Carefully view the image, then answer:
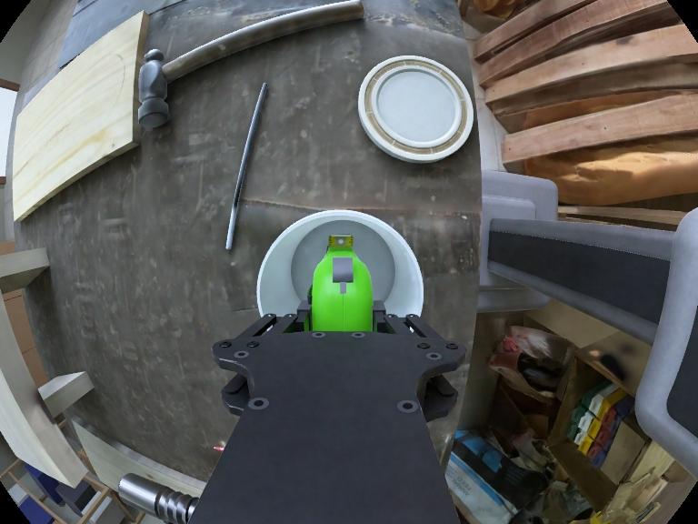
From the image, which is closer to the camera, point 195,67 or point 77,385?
point 195,67

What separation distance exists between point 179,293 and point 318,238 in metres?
0.168

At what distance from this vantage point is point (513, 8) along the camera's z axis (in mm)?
848

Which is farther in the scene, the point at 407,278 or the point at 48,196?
the point at 48,196

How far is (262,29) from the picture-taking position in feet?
0.689

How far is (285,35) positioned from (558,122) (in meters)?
1.029

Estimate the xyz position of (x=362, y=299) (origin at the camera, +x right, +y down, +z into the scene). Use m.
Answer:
(0.007, 0.019, 0.145)

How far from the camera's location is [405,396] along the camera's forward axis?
0.214 ft

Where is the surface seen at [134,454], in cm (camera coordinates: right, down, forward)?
(-37.5, 33.6, 31.2)

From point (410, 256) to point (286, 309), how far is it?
110 millimetres

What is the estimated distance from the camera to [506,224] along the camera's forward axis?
0.701m

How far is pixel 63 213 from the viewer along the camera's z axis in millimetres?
256

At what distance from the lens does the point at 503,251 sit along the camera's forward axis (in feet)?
2.354

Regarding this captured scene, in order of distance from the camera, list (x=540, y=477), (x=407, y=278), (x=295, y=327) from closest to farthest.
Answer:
(x=295, y=327) → (x=407, y=278) → (x=540, y=477)

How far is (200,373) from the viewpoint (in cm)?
28.7

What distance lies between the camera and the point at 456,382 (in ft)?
0.939

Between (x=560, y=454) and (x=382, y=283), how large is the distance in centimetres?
114.2
